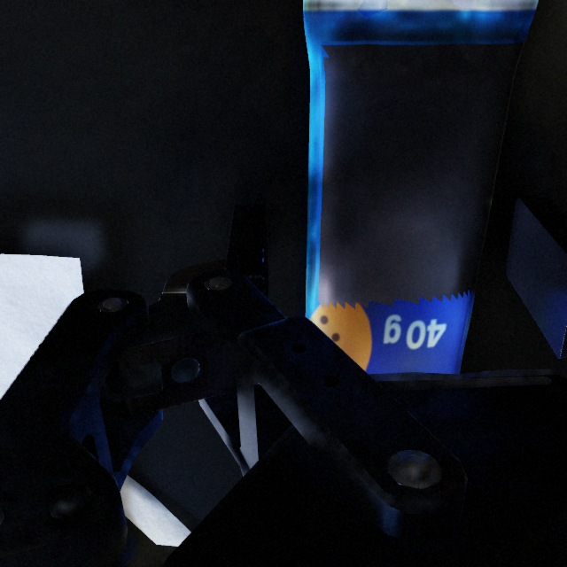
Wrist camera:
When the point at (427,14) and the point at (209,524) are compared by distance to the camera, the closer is the point at (209,524).
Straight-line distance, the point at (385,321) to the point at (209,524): 98 mm.
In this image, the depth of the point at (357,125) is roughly 145 mm.
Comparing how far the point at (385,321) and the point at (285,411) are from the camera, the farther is the point at (385,321).
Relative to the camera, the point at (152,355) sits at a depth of 118 mm.
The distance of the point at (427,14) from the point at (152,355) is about 88 mm.
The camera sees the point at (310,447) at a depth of 90 mm.
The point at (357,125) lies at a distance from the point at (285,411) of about 76 mm.
